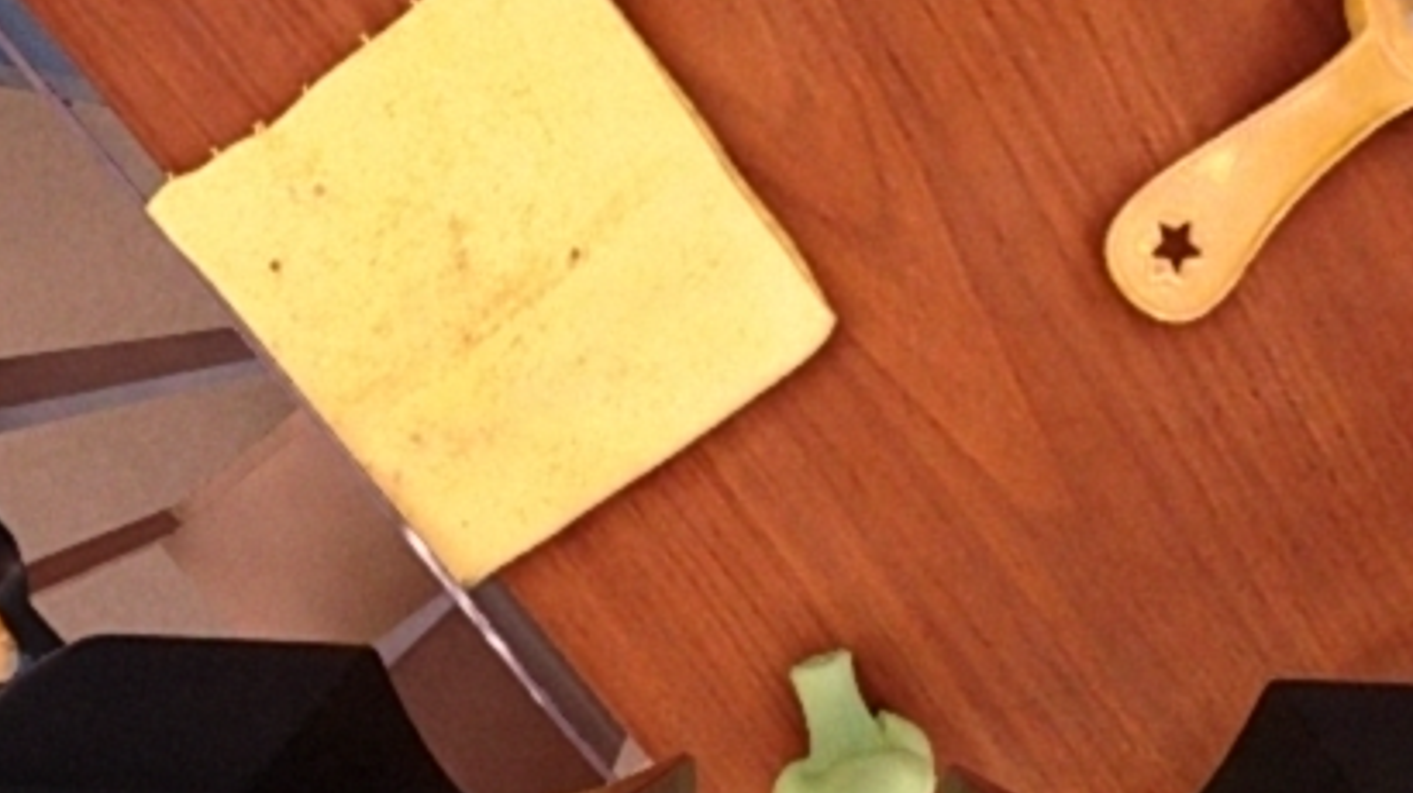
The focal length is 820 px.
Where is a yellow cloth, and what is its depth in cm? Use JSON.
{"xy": [563, 353], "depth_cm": 17.2}
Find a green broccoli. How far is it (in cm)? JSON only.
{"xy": [852, 774], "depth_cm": 16.8}
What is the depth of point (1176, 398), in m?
0.18
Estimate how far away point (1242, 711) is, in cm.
19.2
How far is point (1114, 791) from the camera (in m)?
0.20
